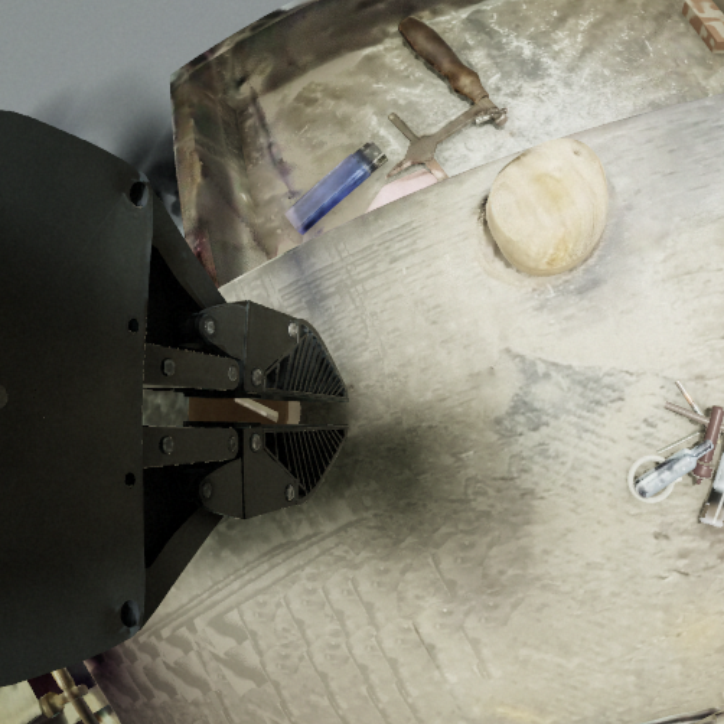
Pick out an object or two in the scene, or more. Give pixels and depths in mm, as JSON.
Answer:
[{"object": "blue lighter", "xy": [328, 199], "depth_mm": 393}]

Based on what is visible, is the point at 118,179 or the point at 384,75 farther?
the point at 384,75

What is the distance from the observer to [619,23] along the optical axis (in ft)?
1.12

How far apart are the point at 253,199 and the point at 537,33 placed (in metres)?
0.27

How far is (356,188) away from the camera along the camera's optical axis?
0.40m

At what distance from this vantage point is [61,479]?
0.221ft

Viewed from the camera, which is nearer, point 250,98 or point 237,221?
point 237,221

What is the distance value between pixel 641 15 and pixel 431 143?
0.712ft

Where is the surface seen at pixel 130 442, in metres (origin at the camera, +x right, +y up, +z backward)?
(-0.039, -0.012, -0.081)

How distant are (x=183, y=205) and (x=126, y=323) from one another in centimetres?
32.7

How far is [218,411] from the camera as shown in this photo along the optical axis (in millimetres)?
267

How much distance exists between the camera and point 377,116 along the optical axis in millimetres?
403

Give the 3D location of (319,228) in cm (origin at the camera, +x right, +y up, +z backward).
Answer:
(-3.6, 10.3, -40.6)

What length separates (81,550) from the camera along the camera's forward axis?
0.07 m

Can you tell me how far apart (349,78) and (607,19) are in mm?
223

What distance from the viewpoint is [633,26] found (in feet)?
1.10

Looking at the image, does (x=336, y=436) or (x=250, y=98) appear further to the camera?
(x=250, y=98)

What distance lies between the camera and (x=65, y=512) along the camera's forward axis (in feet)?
0.22
